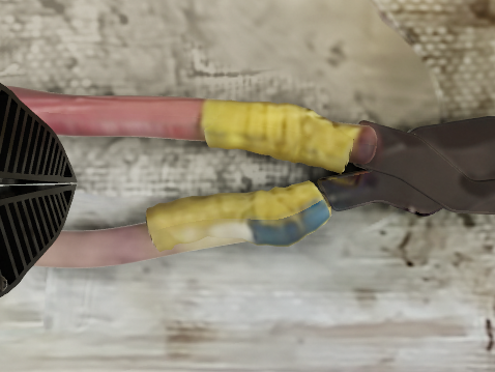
> Suppose you drive the end effector forward by 20mm. Would you still come up short of the pliers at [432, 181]? (Y/N)
Y
> Suppose you drive the end effector forward by 30mm. Would you still come up short of the spot at [106, 101]? (Y/N)
N
> Shift the hand to face the pliers: how much over and up or down in millimeters? Digits only. Count right and up as positive.
124, 0
